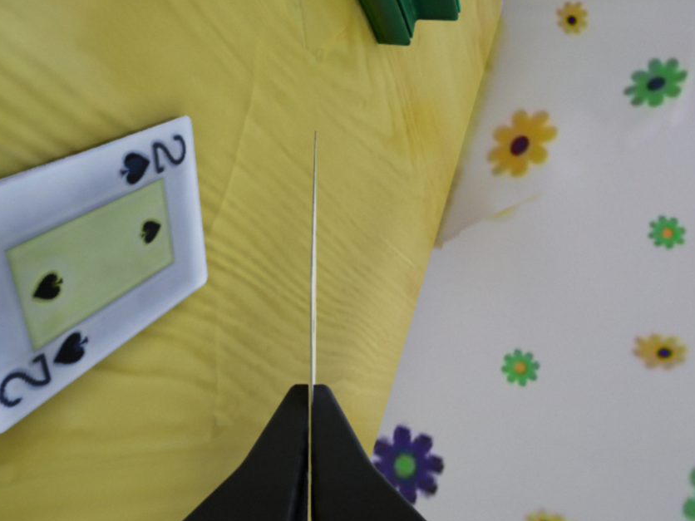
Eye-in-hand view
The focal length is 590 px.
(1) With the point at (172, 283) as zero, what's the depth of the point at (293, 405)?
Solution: -98 millimeters.
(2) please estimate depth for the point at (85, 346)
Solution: 169 millimeters.
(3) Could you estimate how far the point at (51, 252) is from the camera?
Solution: 150 millimeters.
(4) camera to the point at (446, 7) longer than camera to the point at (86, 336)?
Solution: Yes.
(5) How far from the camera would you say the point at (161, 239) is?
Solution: 188 millimeters.
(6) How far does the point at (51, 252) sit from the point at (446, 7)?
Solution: 226 millimeters.
